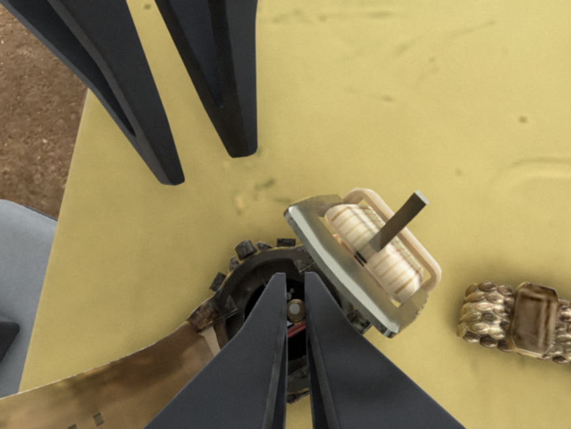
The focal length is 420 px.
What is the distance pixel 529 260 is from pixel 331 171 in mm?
73

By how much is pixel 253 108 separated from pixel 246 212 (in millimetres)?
47

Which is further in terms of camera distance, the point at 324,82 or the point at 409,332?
the point at 324,82

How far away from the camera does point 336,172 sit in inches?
5.99

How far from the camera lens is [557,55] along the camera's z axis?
0.166 m

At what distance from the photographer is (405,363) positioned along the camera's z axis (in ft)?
0.434

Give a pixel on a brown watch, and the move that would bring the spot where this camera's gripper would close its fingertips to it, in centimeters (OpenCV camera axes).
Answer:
[547, 318], offset (7.5, 1.0, 0.8)

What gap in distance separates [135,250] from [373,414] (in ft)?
0.360

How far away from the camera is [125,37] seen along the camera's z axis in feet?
0.282

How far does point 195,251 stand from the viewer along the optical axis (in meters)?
0.144

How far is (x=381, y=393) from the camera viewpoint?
0.060m

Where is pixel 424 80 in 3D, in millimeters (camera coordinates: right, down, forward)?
(54, -52, 163)

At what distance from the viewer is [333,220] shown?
75 mm

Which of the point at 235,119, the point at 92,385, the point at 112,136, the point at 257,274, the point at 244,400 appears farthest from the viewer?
the point at 112,136

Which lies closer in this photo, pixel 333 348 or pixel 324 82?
pixel 333 348

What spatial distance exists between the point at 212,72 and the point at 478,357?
0.119 meters

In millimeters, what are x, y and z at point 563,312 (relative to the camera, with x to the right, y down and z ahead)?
(83, 29, 126)

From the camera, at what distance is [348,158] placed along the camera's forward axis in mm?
154
